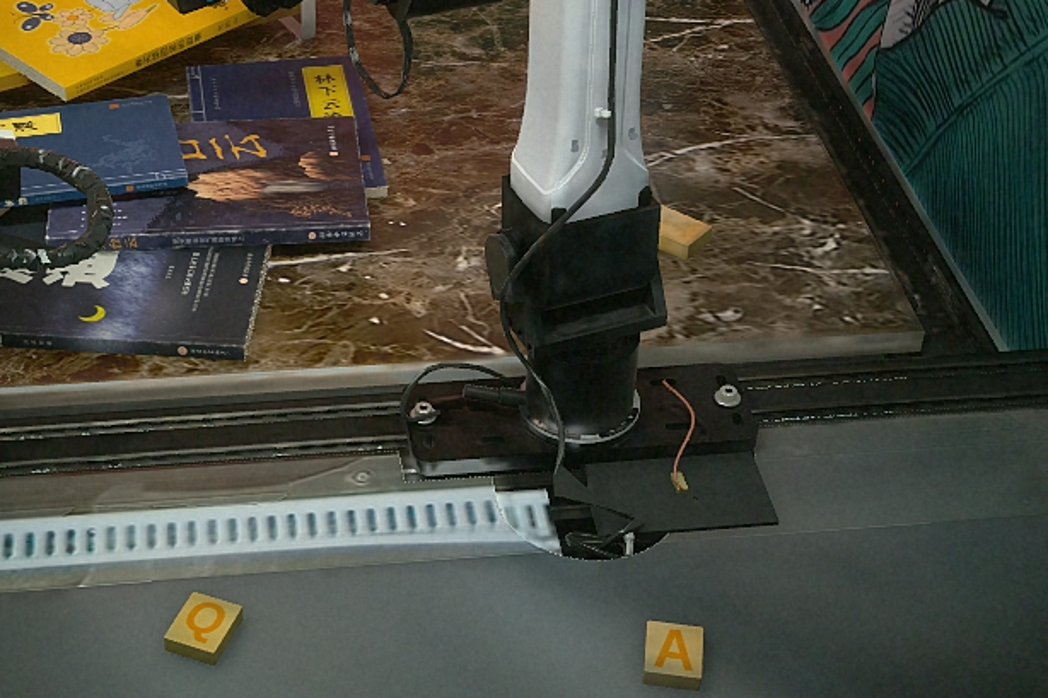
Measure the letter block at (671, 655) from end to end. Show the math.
Real size ≈ 2.9 cm
Edge pixels: (643, 653), (702, 658)
Apparent size = √((702 - 643)² + (658 - 653)²) = 59 px
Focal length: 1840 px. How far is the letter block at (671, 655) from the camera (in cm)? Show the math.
Distance from the camera = focal length · real size / apparent size = 1840 · 2.9 / 59 = 90.4 cm
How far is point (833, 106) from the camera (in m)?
1.474
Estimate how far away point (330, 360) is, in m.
1.128
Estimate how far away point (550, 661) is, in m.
0.930
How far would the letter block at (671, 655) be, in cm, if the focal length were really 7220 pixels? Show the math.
Distance from the camera = focal length · real size / apparent size = 7220 · 2.9 / 59 = 354.9 cm
